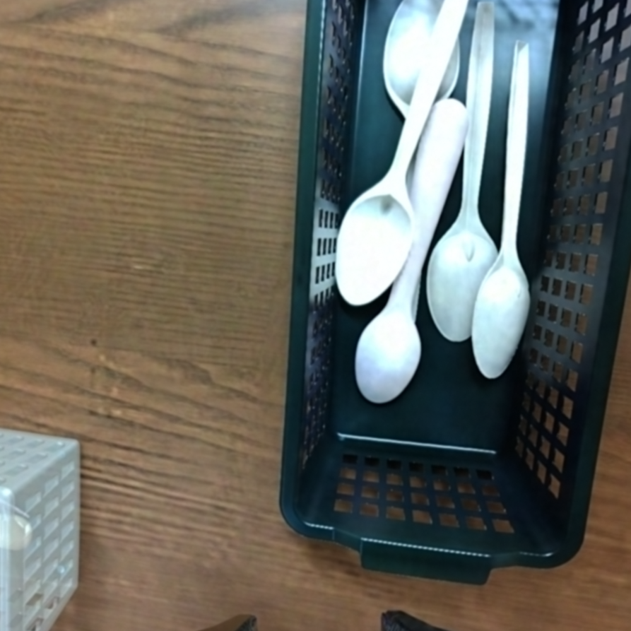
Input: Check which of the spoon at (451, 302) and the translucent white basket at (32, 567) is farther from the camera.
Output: For the spoon at (451, 302) versus the translucent white basket at (32, 567), the deeper object is the translucent white basket.
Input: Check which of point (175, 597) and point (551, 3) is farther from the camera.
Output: For point (175, 597) versus point (551, 3), the deeper object is point (175, 597).
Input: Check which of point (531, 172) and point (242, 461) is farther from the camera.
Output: For point (531, 172) versus point (242, 461), the deeper object is point (242, 461).
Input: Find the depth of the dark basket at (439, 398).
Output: In this image, the depth of the dark basket at (439, 398) is roughly 31.0 centimeters.
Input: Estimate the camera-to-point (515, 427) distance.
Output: From the lens, point (515, 427) is about 29.7 centimeters away.
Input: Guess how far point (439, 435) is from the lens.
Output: From where the picture was taken, point (439, 435) is about 31.3 centimeters away.
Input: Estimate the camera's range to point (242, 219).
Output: The estimated depth of point (242, 219) from the camera is 31.2 centimeters.
